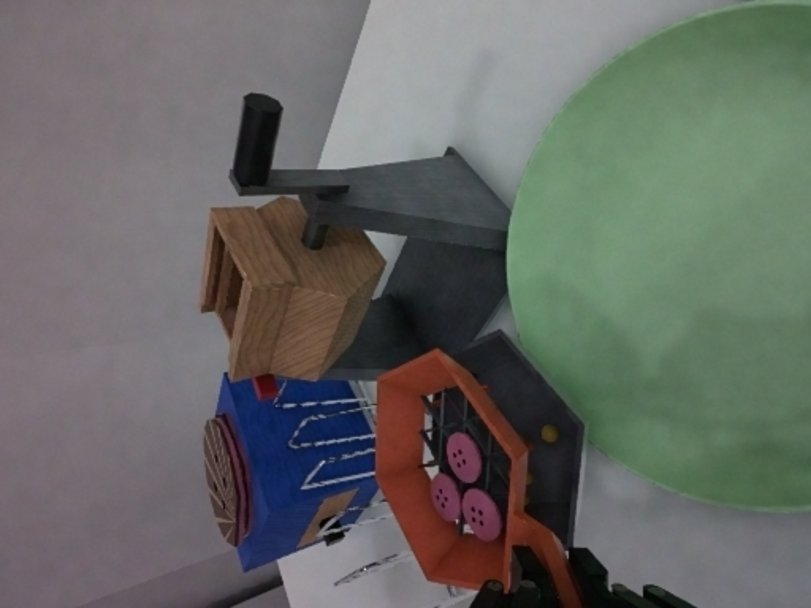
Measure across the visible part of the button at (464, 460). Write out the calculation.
Real span ≈ 2.3 cm
Edges: (454, 433), (473, 481)
Span in pixels = √((473 − 454)² + (481 − 433)²) = 52 px
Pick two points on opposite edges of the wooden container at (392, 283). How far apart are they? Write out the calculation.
Real span ≈ 18.0 cm
Edges: (207, 231), (497, 313)
Span in pixels = √((497 − 207)² + (313 − 231)²) = 301 px
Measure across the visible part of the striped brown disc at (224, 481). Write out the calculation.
Real span ≈ 11.4 cm
Edges: (212, 418), (237, 545)
Span in pixels = √((237 − 212)² + (545 − 418)²) = 129 px
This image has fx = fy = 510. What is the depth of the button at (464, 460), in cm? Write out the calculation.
Depth = focal length × real span ÷ span in pixels = 510 × 2.3 ÷ 52 = 22.6 cm
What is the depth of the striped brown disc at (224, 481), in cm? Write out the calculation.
Depth = focal length × real span ÷ span in pixels = 510 × 11.4 ÷ 129 = 45.1 cm
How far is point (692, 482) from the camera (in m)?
0.22
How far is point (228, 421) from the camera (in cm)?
46.1
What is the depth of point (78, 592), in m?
1.30
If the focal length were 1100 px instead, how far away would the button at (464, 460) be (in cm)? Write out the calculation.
Depth = focal length × real span ÷ span in pixels = 1100 × 2.3 ÷ 52 = 48.7 cm
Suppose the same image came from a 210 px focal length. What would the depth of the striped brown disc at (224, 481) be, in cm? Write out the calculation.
Depth = focal length × real span ÷ span in pixels = 210 × 11.4 ÷ 129 = 18.6 cm
